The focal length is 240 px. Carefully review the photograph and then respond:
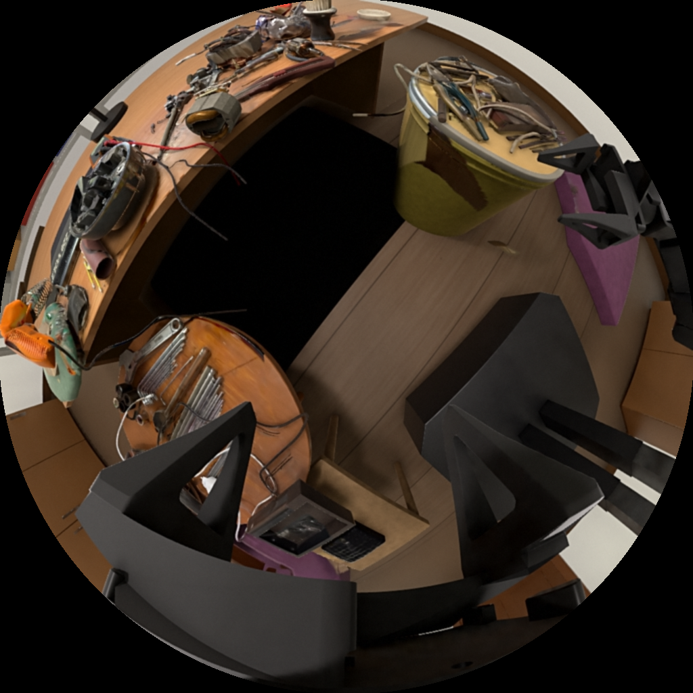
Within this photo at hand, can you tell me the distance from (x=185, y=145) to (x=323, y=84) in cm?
89.5

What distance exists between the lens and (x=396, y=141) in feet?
2.24

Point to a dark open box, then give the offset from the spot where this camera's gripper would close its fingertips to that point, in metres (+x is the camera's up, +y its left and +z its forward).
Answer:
(294, 505), offset (-0.229, 0.086, 0.222)

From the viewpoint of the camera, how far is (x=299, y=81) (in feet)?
0.62

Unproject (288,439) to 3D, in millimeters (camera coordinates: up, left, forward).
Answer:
(-165, 103, 396)

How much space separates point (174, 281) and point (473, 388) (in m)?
1.06

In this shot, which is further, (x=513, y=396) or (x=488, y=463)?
(x=513, y=396)

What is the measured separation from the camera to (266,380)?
386mm

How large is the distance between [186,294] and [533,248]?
1378 millimetres

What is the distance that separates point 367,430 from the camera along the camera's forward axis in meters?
0.79

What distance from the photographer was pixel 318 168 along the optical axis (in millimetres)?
695

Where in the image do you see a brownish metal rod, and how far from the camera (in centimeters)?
[162,413], 37.3 centimeters

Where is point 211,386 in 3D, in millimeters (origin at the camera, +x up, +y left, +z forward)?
(-71, 243, 381)

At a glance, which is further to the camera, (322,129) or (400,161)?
(322,129)

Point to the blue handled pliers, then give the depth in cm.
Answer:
[439,91], 23.2 cm

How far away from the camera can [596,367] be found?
75.8 centimetres

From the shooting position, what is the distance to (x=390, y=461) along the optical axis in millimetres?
798

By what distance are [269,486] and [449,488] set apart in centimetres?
77.4

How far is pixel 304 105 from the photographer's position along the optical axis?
2.165 feet

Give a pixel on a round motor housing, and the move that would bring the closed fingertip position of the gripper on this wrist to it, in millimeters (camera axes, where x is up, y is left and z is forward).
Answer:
[120,212], offset (200, 283, 62)

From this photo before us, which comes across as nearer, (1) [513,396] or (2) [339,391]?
(1) [513,396]
